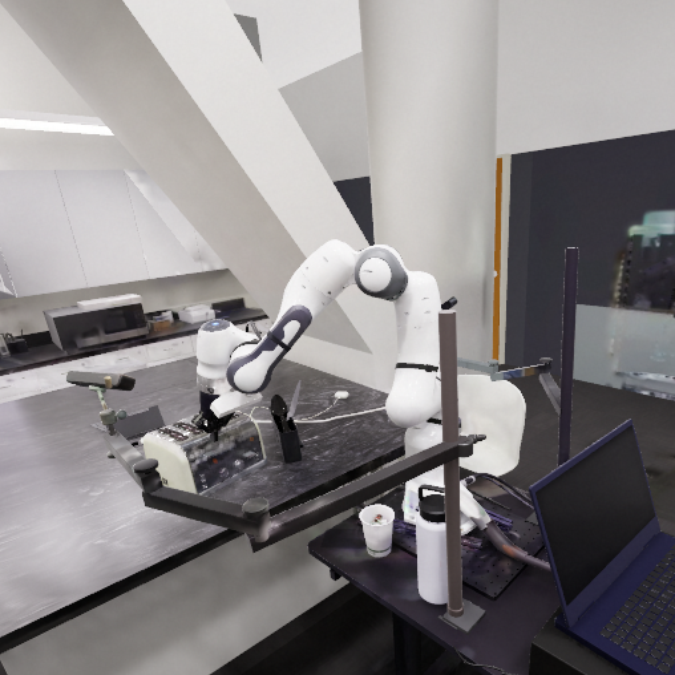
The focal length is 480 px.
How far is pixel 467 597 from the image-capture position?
39.20 inches

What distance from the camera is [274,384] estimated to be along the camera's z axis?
231.0cm

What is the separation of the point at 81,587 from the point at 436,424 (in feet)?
2.97

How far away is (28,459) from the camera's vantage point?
1.77 metres

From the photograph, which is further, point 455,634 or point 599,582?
point 455,634

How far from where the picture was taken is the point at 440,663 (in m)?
1.65

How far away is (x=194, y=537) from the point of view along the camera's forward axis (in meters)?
1.20

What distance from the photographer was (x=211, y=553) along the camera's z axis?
5.838 ft

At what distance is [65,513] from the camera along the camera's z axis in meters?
1.38

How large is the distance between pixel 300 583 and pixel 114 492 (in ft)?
3.32

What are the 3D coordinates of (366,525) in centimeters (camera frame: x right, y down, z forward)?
(7.4, 47.2, 114.1)

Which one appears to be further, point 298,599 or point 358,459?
point 298,599

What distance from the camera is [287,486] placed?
54.53 inches

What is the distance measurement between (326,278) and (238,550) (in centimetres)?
128.1

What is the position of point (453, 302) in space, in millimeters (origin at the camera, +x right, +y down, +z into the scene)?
(421, -118, 1705)

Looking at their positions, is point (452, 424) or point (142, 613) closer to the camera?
point (452, 424)

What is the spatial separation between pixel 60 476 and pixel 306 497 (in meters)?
0.86
